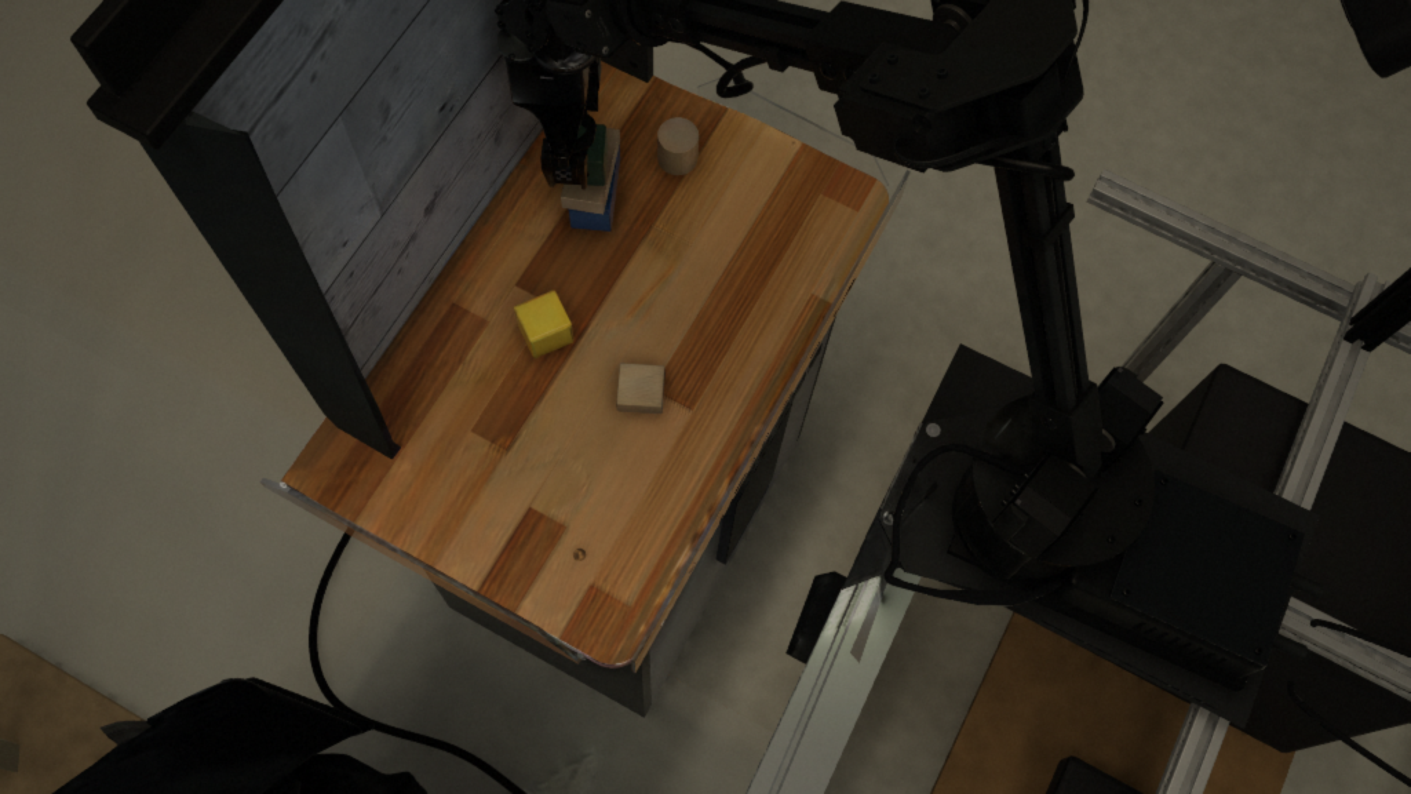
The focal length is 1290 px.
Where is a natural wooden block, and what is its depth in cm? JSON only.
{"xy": [644, 389], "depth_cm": 85.2}
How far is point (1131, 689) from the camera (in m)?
1.183
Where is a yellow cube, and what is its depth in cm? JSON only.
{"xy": [550, 334], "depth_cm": 85.0}
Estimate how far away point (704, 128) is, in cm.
94.6
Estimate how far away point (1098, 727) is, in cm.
116.9
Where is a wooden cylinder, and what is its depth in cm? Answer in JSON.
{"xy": [685, 153], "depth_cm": 90.5}
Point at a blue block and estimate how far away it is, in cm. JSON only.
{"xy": [604, 225], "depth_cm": 90.1}
